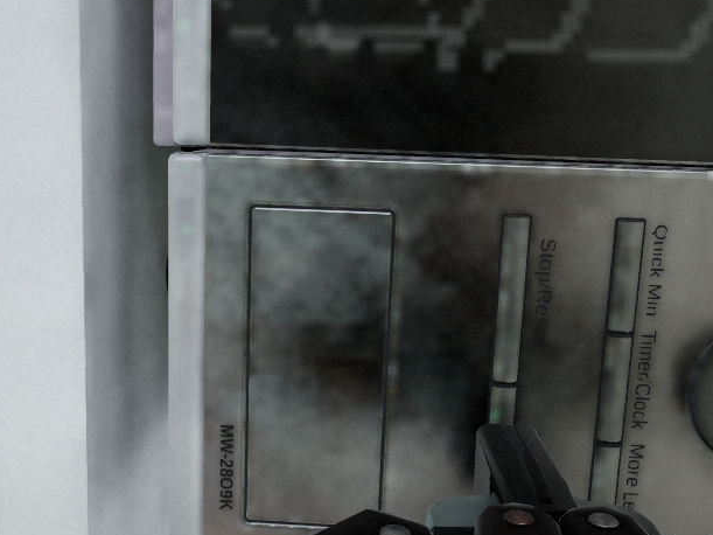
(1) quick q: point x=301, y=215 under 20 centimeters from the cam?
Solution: yes
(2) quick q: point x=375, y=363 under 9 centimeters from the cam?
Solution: no
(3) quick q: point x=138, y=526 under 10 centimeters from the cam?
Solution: no
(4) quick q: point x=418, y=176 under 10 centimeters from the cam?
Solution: no
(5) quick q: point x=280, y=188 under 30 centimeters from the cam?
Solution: yes
